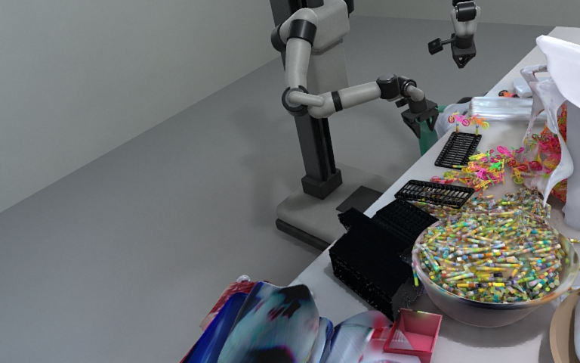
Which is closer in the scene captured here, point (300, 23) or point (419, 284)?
point (419, 284)

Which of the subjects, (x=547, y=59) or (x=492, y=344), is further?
(x=547, y=59)

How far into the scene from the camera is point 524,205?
4.120ft

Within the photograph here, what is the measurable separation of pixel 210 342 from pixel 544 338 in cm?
73.4

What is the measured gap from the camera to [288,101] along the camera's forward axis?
138.4 centimetres

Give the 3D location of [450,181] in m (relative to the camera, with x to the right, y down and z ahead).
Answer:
(0.513, 0.001, 1.427)

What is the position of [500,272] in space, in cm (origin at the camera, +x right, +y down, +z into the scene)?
(43.9, 19.0, 93.1)

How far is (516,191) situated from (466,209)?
19.9cm

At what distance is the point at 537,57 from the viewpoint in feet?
6.78

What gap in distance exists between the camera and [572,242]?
3.825ft

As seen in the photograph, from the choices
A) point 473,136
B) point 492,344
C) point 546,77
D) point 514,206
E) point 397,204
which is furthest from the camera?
point 546,77

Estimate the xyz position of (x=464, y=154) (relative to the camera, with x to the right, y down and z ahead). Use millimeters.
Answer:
(611, -94, 1566)

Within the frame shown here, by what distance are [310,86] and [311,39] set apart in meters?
0.32

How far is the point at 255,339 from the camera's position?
92.4cm

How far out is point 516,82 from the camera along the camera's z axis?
1856mm

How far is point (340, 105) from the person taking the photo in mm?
1364

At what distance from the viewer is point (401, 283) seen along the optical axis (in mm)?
1038

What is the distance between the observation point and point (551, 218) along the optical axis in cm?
124.8

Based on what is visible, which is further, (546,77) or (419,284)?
(546,77)

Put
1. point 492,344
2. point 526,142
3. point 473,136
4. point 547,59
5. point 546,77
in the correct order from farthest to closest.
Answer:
point 546,77, point 473,136, point 526,142, point 547,59, point 492,344

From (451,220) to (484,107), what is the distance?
2.575ft

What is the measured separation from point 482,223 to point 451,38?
2.236ft

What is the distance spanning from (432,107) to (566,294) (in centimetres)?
65.2
